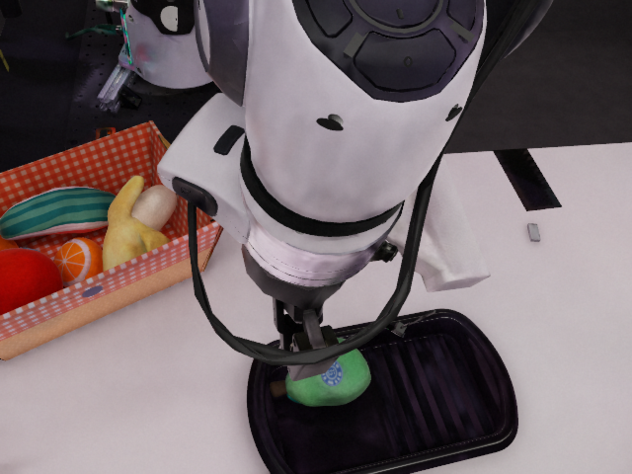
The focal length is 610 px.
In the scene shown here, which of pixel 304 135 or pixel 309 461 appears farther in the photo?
pixel 309 461

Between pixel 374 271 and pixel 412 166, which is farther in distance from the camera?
pixel 374 271

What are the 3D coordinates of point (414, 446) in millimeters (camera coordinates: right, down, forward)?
(93, 199, 581)

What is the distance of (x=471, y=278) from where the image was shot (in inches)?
14.27

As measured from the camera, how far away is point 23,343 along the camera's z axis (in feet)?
1.960

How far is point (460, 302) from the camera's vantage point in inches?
27.15

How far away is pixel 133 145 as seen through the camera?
0.699 metres

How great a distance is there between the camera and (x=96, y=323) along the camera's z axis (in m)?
0.646

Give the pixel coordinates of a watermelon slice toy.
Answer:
(83, 205)

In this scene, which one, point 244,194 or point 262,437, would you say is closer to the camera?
point 244,194

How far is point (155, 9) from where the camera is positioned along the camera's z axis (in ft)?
2.646

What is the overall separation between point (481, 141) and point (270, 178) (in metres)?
1.862

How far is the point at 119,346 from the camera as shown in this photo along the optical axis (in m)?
0.631

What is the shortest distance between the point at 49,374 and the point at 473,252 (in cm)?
44.8

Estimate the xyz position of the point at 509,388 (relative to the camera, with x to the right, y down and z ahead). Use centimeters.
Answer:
(18.7, 14.7, 59.4)

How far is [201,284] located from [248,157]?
0.250 ft

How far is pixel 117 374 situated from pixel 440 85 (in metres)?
0.509

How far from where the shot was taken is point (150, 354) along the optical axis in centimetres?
62.7
